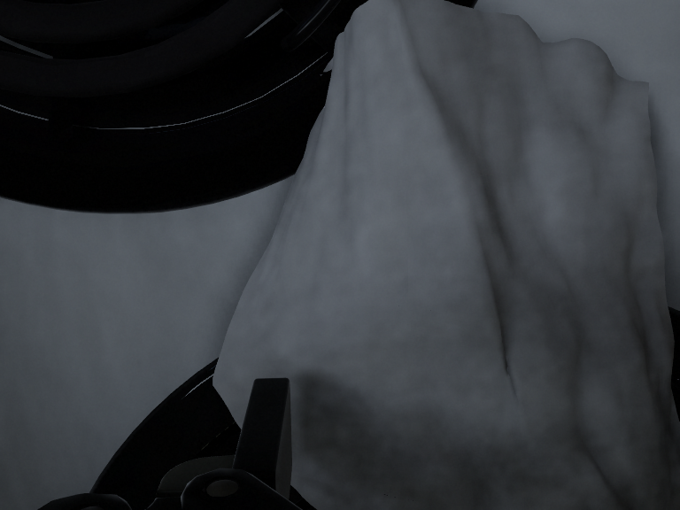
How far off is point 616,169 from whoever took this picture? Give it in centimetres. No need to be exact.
17 cm
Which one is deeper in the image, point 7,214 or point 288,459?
point 7,214
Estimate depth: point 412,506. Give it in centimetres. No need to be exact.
17 cm
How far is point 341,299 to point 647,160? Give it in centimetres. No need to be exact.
8 cm
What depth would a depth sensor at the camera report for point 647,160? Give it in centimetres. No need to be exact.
17 cm
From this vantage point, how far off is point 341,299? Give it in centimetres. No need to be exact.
16 cm
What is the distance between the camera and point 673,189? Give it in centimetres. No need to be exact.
19 cm
